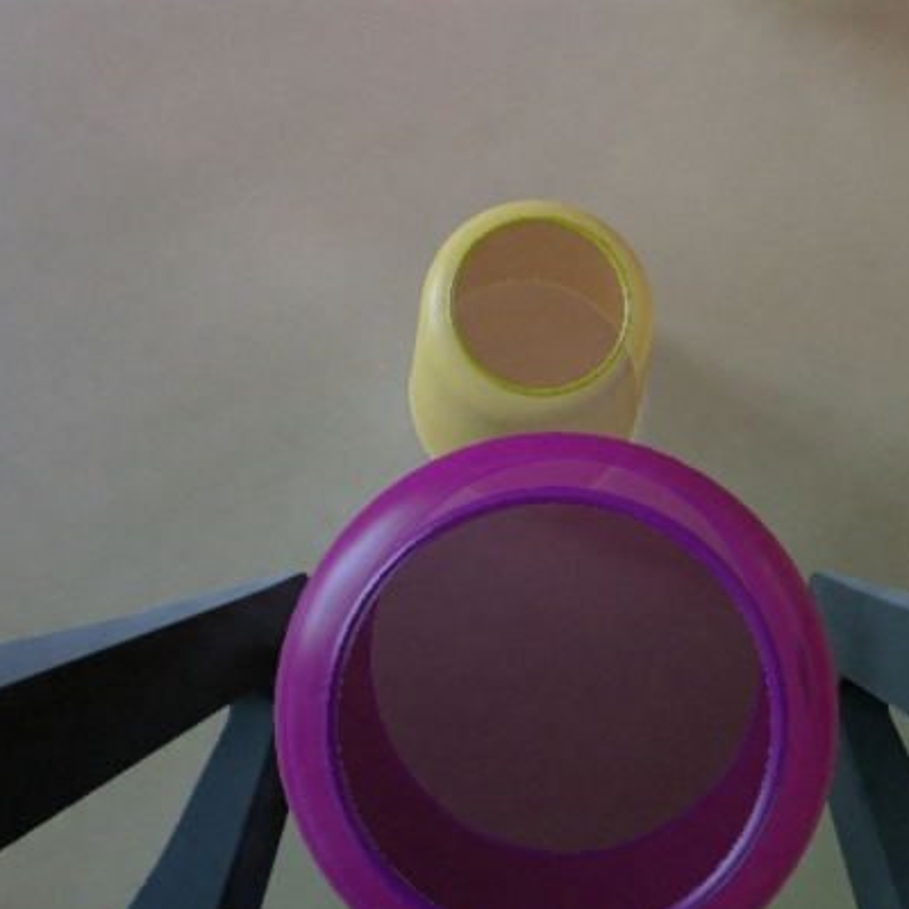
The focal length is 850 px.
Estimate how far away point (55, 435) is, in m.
0.272
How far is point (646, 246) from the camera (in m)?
0.292
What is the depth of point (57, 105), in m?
0.280
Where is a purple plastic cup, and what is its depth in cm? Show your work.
Location: (657, 739)
Edges: (274, 697), (837, 697)
Apparent span = 837 − 274 = 563 px
Actual span ≈ 5.4 cm
Distance from the camera = focal length × actual span ÷ apparent span = 850 × 5.4 ÷ 563 = 8.2 cm
